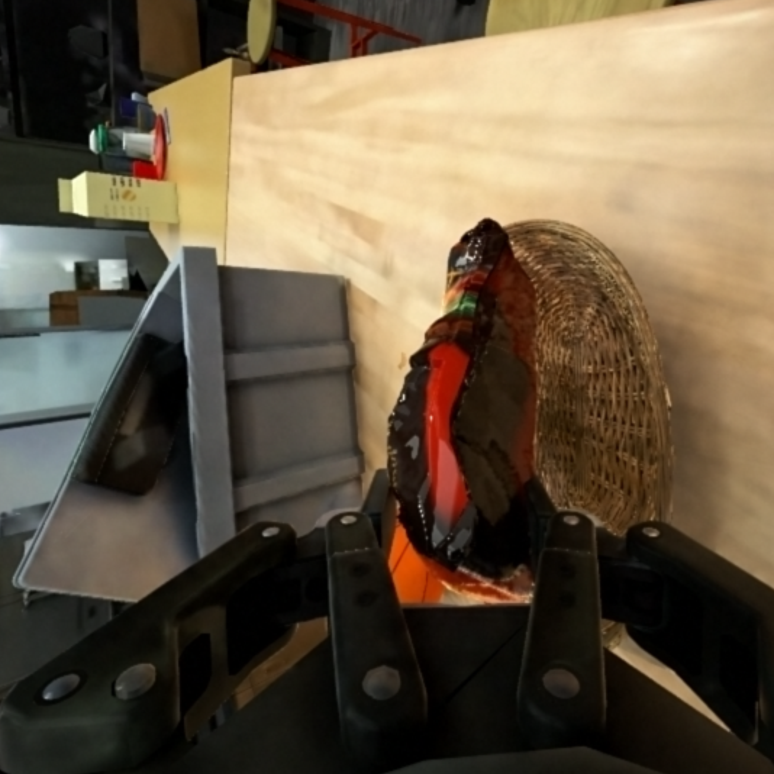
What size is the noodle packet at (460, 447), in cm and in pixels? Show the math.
Physical span ≈ 13.9 cm
Edge pixels: (456, 592), (468, 230)
Apparent span = sqrt((468 - 456)^2 + (592 - 230)^2) = 362 px
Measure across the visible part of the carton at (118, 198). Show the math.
Physical span ≈ 13.6 cm
Edge pixels: (117, 218), (120, 175)
Apparent span = sqrt((120 - 117)^2 + (218 - 175)^2) = 43 px
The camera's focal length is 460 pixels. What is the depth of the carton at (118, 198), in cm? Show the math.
Distance = focal length * physical span / apparent span = 460 * 13.6 / 43 = 145.5 cm
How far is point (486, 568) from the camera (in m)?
0.126
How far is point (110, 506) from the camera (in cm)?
36.0
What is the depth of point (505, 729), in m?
0.063
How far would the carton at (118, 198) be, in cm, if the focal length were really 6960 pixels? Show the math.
Distance = focal length * physical span / apparent span = 6960 * 13.6 / 43 = 2201.3 cm
